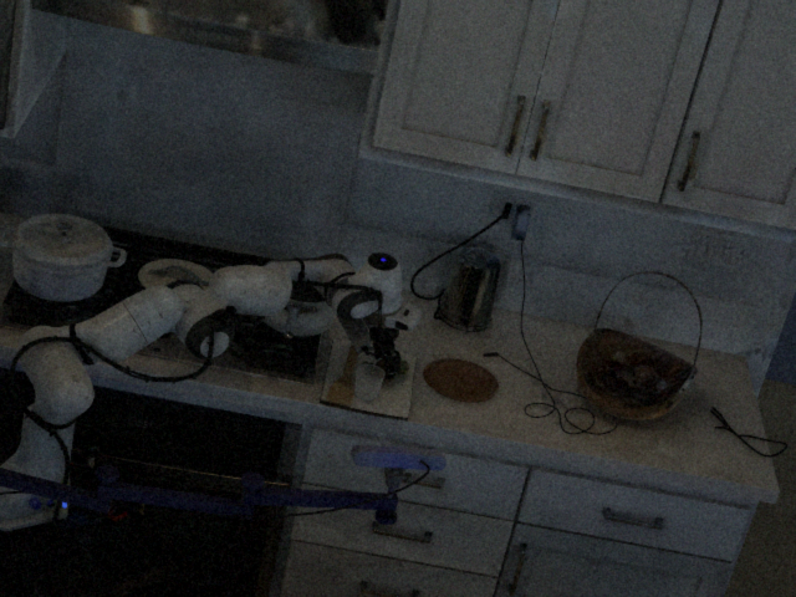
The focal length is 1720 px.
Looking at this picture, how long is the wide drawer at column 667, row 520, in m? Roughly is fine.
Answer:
0.5
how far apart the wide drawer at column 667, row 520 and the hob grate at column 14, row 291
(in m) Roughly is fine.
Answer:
1.7
